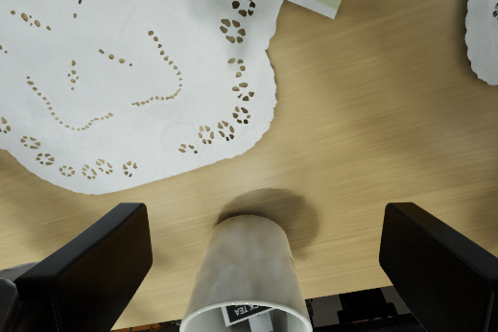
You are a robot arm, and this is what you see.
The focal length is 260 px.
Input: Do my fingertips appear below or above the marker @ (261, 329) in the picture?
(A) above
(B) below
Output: A
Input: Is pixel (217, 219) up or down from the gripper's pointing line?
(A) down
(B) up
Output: A
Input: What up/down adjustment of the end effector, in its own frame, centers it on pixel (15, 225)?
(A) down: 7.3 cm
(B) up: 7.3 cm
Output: A
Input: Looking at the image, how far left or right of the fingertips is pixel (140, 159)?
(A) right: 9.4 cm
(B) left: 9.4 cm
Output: B
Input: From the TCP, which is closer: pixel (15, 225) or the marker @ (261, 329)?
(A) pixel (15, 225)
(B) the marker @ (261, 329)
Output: B
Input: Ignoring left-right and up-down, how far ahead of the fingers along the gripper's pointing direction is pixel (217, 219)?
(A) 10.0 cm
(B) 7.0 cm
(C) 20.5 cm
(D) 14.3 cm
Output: D
